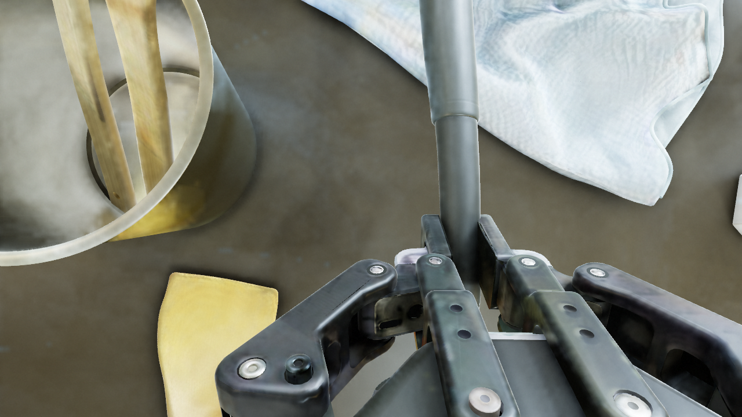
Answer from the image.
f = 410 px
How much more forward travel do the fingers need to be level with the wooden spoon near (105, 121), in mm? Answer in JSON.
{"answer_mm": 65}
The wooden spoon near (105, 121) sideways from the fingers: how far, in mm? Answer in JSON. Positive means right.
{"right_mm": -183}
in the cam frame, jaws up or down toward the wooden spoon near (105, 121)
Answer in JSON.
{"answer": "up"}
